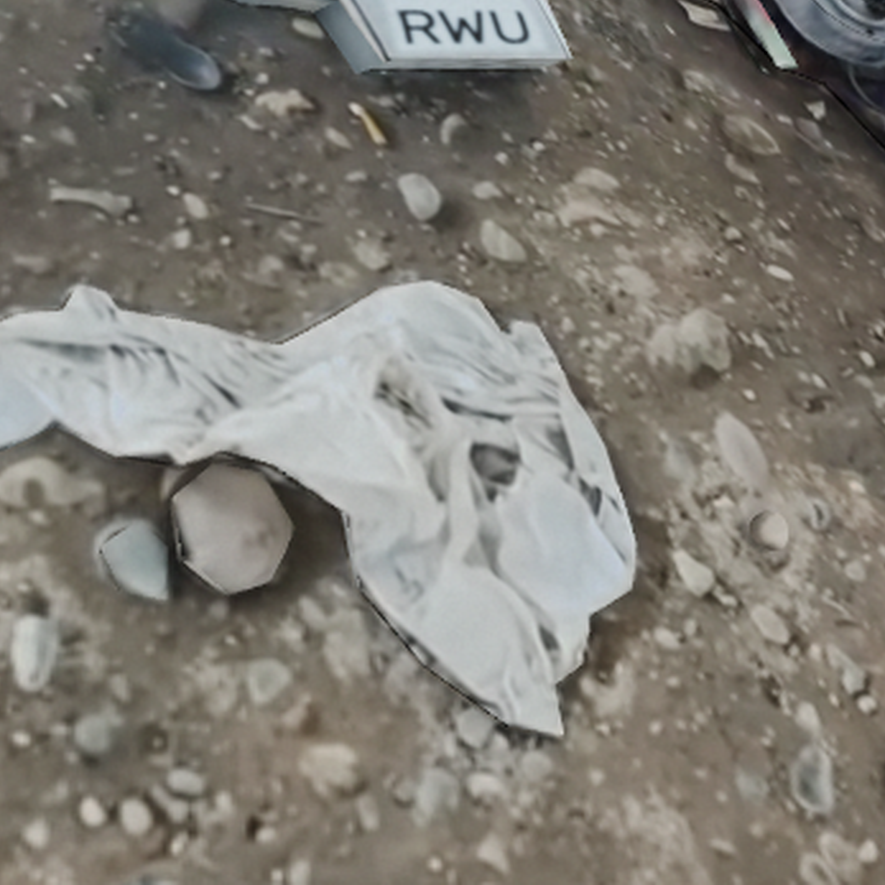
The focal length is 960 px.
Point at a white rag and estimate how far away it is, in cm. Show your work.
Location: (462, 531)
Endpoints: (51, 311), (632, 575)
Span in the image = sqrt((632 - 51)**2 + (575 - 311)**2) = 638 px
Real span ~ 32.4 cm
Distance = focal length * real span / span in the image = 960 * 32.4 / 638 = 48.8 cm
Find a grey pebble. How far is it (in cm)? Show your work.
Location: (136, 544)
Endpoints: (133, 522), (133, 593)
Span in the image = 593 - 522 = 71 px
Real span ~ 3.3 cm
Distance = focal length * real span / span in the image = 960 * 3.3 / 71 = 44.6 cm
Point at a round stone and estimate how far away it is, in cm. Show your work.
Location: (205, 516)
Endpoints: (178, 560), (279, 499)
Span in the image = sqrt((279 - 178)**2 + (560 - 499)**2) = 118 px
Real span ~ 5.3 cm
Distance = focal length * real span / span in the image = 960 * 5.3 / 118 = 43.1 cm
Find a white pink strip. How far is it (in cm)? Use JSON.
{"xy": [784, 57], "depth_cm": 84.1}
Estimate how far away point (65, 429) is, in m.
0.452
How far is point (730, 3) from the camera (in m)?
0.898
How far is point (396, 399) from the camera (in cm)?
50.6
